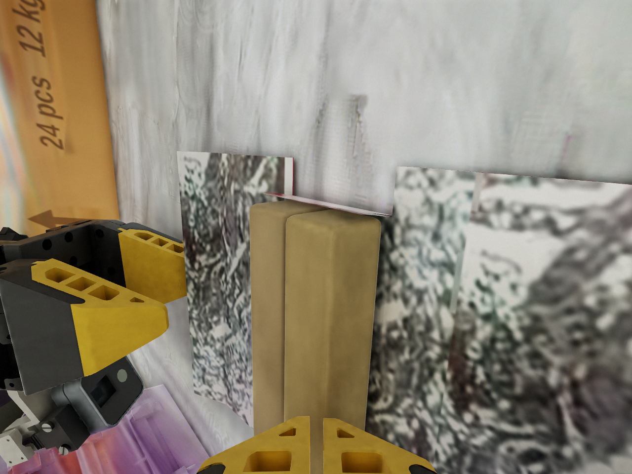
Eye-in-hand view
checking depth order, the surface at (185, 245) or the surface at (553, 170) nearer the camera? the surface at (553, 170)
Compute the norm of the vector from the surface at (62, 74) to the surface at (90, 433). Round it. 30 cm
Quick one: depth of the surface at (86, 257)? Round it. 22 cm
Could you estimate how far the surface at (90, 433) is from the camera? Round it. 22 cm
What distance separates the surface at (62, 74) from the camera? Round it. 32 cm
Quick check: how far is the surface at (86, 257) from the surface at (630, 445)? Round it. 26 cm
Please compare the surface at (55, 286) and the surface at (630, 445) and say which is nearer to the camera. the surface at (630, 445)
